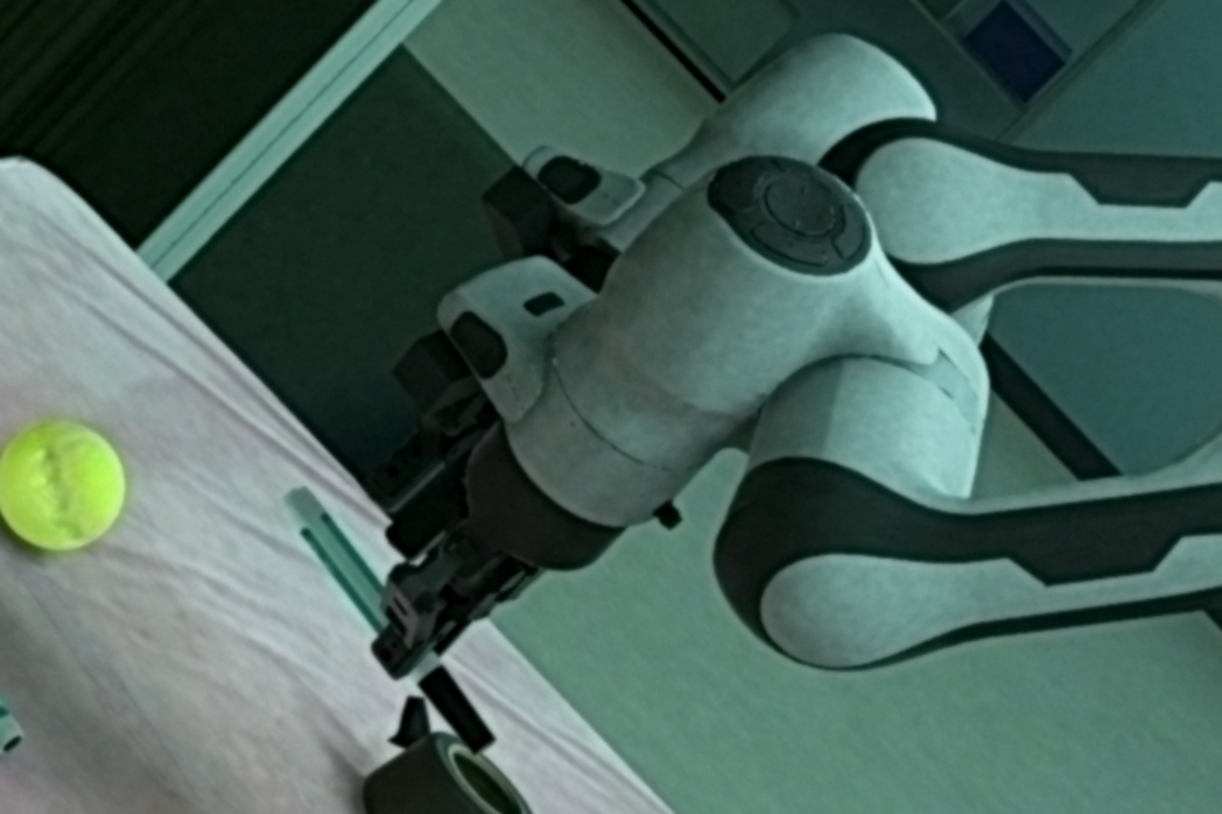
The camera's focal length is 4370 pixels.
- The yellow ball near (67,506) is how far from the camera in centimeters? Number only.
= 228
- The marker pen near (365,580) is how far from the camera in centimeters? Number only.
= 205
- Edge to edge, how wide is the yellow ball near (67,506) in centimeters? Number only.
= 7
